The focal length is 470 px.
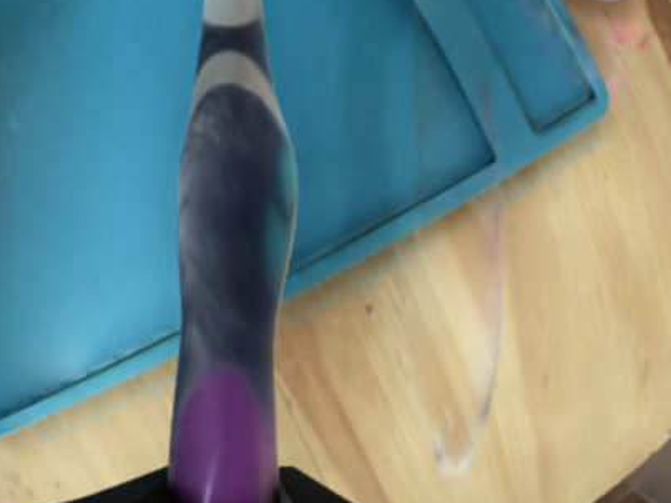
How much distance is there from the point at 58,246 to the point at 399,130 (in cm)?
8.3

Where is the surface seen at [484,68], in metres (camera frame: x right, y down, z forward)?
(0.037, -0.043, 0.105)

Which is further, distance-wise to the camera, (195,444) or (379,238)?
(379,238)

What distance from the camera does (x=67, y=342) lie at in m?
0.097

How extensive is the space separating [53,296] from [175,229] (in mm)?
34

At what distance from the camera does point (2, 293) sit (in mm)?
93

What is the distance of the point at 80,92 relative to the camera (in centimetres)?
9.3

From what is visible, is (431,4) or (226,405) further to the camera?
(431,4)

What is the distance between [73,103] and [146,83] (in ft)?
0.060

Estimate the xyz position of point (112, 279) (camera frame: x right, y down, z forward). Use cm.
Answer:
(-5.0, 0.7, 9.8)

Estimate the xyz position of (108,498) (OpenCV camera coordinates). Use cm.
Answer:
(-2.5, 2.9, 4.4)

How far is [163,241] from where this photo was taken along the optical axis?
0.324 ft

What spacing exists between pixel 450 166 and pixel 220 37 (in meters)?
0.068

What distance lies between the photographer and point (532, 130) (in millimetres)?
111

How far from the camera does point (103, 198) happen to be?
96mm

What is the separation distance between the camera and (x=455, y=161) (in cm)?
10.8

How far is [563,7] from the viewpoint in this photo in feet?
0.355

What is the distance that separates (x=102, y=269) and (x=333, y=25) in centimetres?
7.8

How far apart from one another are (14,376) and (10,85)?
0.239 feet

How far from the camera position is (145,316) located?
99 mm
